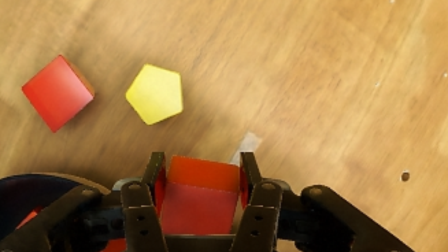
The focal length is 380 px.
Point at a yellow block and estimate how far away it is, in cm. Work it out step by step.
Pixel: (166, 86)
Edges: (135, 109), (180, 74)
Size in the image = √((180 - 135)² + (109 - 74)²) = 57 px
Physical size ≈ 3.8 cm
Distance from the camera = focal length · physical size / size in the image = 380 · 3.8 / 57 = 25.3 cm
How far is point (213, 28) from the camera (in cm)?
28.9
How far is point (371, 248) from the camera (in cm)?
10.5
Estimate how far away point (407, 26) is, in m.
0.302
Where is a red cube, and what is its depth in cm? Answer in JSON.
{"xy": [55, 99], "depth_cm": 25.2}
